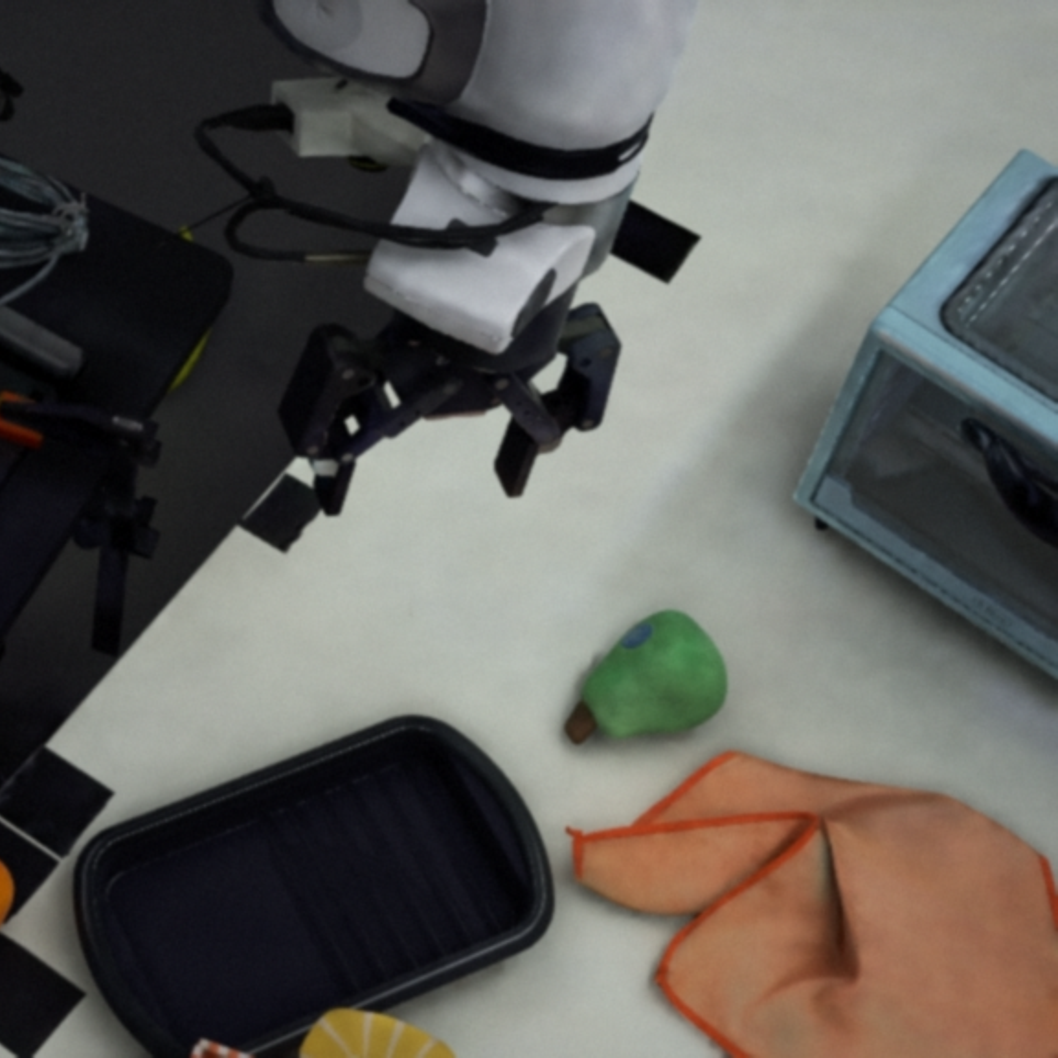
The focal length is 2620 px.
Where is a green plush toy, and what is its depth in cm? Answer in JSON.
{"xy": [664, 665], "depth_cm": 147.3}
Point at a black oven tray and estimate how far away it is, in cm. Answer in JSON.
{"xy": [232, 924], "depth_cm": 141.4}
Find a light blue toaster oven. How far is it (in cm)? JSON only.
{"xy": [939, 414], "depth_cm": 145.6}
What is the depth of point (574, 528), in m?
1.590
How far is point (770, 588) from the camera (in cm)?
158.4
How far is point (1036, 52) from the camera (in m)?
1.870
